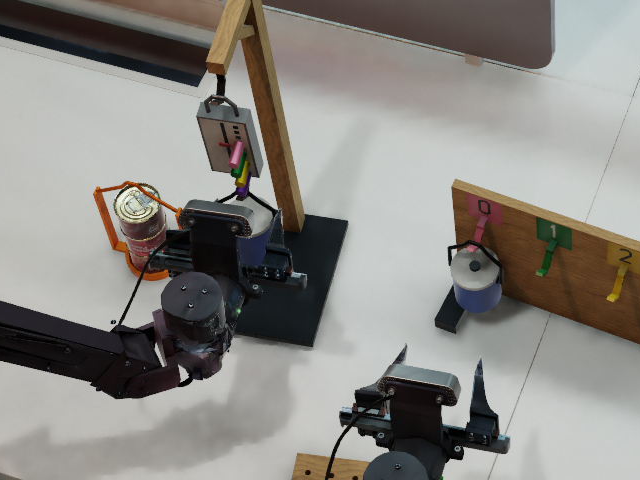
### From where this photo was taken, how far away is the orange holder near (105, 215)?
The orange holder near (105, 215) sits about 2.29 m away.

### Estimate how far from the lens the spot at (288, 308) is.
Roughly 2.26 m from the viewpoint.

### Give the depth of the dark red can near (155, 219) relative to the camera.
Approximately 2.23 m.

### Check whether the distance from the camera to the spot at (420, 40) is below 1 m. Write 1 for yes and 0 for no.
0

